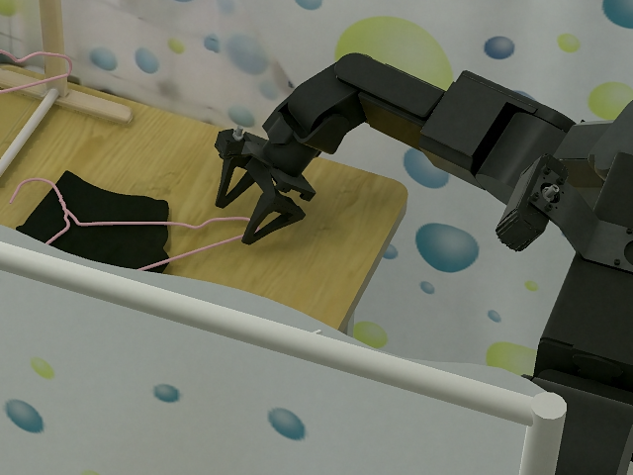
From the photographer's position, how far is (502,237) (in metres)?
1.724

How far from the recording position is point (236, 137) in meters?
2.349

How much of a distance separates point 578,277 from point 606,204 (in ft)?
0.328

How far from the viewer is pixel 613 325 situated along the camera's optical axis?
5.515 feet

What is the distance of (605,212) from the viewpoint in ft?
5.844

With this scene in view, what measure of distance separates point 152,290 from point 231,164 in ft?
3.897

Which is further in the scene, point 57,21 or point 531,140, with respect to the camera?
point 57,21

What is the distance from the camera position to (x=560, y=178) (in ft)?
5.721

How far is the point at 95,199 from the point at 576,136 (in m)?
0.683

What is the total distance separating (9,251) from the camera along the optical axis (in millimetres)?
1282

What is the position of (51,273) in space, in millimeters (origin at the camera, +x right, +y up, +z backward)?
(-169, -23, -1274)

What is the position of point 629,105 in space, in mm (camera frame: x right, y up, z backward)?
(309, 130, -1968)

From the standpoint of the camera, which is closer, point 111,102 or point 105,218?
point 105,218

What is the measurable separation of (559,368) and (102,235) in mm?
893

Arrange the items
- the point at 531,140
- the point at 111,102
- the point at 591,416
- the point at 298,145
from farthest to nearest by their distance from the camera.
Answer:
1. the point at 111,102
2. the point at 298,145
3. the point at 531,140
4. the point at 591,416

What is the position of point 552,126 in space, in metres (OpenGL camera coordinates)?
(0.263, 0.124, -2.228)

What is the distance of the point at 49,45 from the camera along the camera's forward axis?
2568 mm

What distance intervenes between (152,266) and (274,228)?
0.156 m

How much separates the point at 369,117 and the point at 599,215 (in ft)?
2.123

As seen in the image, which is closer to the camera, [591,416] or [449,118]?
[591,416]

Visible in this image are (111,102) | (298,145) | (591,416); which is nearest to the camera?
(591,416)

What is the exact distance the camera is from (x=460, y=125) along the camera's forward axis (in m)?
2.279

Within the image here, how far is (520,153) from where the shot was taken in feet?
7.303
